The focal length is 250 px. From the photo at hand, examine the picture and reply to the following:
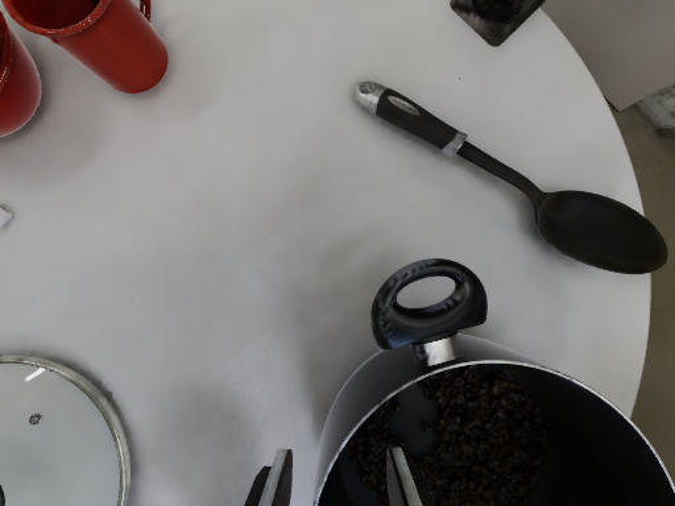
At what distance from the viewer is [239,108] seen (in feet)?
0.91

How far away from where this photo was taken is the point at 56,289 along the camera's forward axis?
268 millimetres

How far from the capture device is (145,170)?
275 millimetres

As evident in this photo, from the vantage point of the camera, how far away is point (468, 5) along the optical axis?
0.28 meters

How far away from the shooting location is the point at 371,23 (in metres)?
0.28

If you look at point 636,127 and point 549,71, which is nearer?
point 549,71

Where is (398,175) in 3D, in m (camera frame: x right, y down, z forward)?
(0.068, -0.086, 0.275)

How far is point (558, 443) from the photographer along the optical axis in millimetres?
242

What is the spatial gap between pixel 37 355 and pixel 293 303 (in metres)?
0.28

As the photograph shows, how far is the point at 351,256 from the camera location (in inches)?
10.66

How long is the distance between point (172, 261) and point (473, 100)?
38.2 centimetres

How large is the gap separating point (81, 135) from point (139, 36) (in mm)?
129

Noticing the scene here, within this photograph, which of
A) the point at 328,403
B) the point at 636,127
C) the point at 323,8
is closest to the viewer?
the point at 328,403

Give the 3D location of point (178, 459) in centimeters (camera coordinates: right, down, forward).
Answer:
(-16.7, 21.7, 26.0)

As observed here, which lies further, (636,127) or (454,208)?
(636,127)

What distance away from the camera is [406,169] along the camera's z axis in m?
0.28

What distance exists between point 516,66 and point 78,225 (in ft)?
1.72
